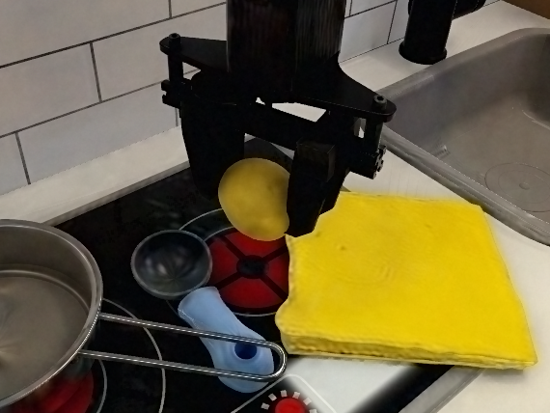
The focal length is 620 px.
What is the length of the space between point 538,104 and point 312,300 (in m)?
0.368

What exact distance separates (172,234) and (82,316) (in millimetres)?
55

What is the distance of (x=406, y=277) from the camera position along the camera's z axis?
29.0 cm

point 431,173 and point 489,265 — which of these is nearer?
point 489,265

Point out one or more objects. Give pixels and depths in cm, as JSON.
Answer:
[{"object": "yellow potato", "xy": [265, 190], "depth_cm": 25.3}, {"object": "yellow cloth", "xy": [374, 306], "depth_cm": 27.5}]

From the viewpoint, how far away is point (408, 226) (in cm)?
31.7

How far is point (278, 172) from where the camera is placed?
260 millimetres

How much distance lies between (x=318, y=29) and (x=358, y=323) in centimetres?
12.3

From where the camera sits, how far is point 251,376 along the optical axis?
217 millimetres

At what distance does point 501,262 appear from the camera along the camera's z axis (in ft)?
0.989

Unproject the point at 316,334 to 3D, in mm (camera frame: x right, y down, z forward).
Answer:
(18, 54, 258)

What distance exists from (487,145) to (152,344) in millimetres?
354

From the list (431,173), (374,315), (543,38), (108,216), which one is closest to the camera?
(374,315)

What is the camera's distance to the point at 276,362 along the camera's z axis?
0.849 ft

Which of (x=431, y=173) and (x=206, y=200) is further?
(x=431, y=173)

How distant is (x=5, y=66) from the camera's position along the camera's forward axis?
29.8cm

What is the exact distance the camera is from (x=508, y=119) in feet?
1.759

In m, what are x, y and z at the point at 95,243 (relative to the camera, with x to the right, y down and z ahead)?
(-0.090, 0.019, 0.306)
